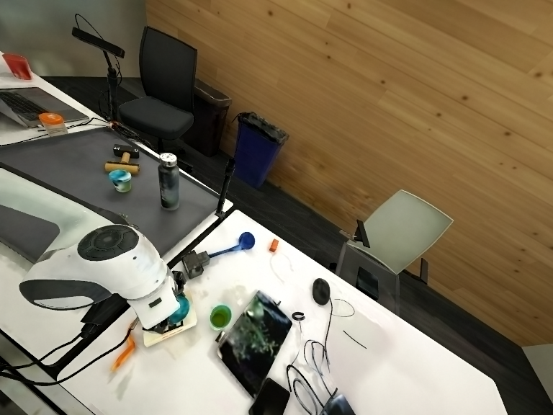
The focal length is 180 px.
- the tablet at column 258, row 346 distance from the wooden roller at column 129, row 167: 0.95 m.
- point column 19, row 243 distance from the red tumbler at column 24, row 73: 1.19 m.
- point column 115, row 282 distance from point column 99, row 338: 0.39 m.
- point column 141, row 268 distance from the ladle at column 196, row 265: 0.39 m.
- the dark flask at column 166, row 181 distance from point column 315, row 355: 0.86 m.
- point column 286, row 204 distance from point column 352, row 372: 1.82 m.
- closer to camera (the ladle at column 196, row 265 vs the wooden roller at column 129, row 167): The ladle.
